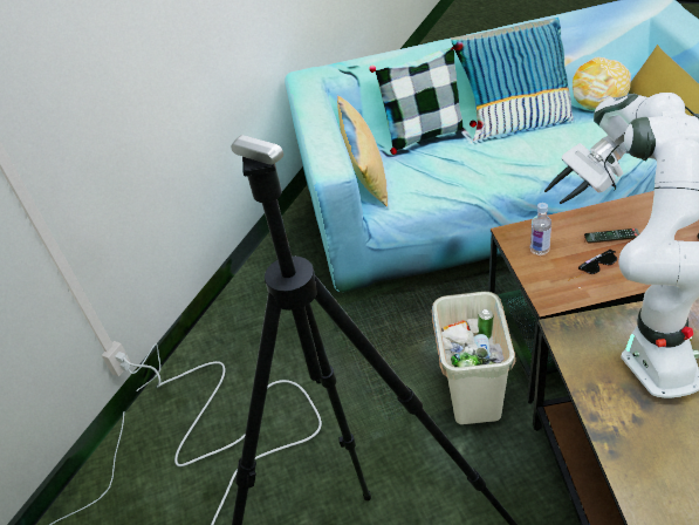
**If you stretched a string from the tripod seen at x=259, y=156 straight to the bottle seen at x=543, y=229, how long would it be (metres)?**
Approximately 1.51 metres.

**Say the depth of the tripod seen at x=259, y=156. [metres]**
Estimated at 1.08 metres.

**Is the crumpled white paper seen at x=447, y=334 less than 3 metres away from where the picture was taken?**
yes

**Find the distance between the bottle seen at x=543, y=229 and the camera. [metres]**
2.37 metres.

